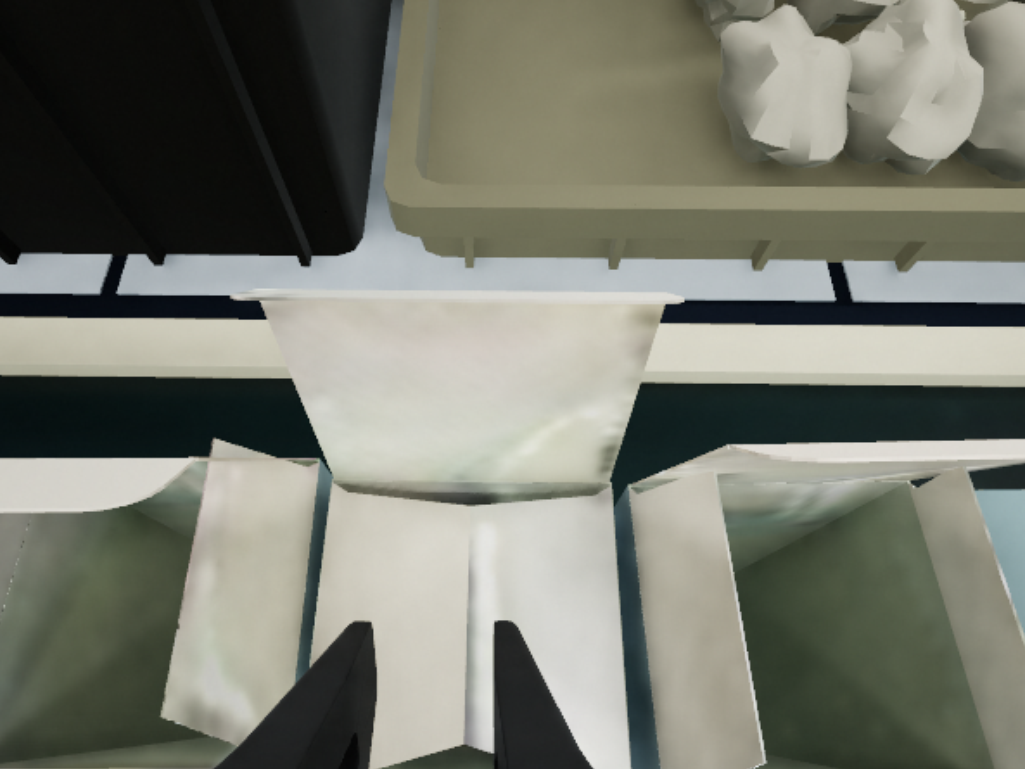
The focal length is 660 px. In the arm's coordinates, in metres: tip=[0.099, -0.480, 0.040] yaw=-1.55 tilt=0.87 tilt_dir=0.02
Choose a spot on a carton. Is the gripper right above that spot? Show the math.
Carton: pixel (763, 584)
Spot straight below the gripper: (451, 665)
Error right in the image ~ 0.110 m
Error up in the image ~ 0.032 m
Image right, in the arm's axes = (cos(yaw), sin(yaw)) = (cos(-1.55), sin(-1.55)) = (0.021, -1.000)
Image up, in the arm's axes = (-sin(yaw), cos(yaw)) = (1.000, 0.021)
Move = error right * image right + error up * image up = 0.110 * (0.021, -1.000) + 0.032 * (1.000, 0.021) = (0.034, -0.109) m
Target = tip + move = (0.099, -0.480) + (0.034, -0.109) = (0.133, -0.589) m
Distance to move = sqrt(0.034**2 + (-0.109)**2) = 0.114 m
Lined up (within 0.02 m)? 0.114 >= 0.02, so no
